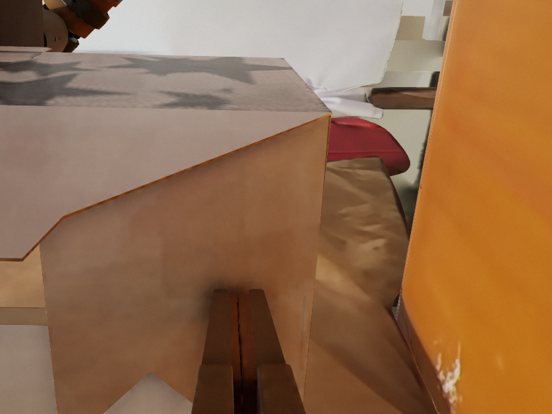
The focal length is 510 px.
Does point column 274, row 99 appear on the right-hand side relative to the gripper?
yep
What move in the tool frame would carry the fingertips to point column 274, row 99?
1.2 centimeters right, 5.5 centimeters up, 3.2 centimeters forward
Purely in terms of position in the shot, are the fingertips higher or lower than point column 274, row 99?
lower
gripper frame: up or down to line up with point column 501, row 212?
down
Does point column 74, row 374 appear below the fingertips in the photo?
yep
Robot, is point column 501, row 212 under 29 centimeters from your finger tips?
nope
